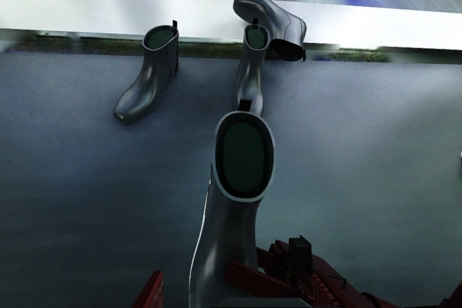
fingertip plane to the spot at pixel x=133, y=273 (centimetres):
26.7
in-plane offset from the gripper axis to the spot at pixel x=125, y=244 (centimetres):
left: 20.2 / down: 10.5
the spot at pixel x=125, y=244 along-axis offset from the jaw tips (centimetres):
28.4
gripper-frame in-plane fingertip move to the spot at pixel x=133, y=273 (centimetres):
left: 17.6 / down: 15.1
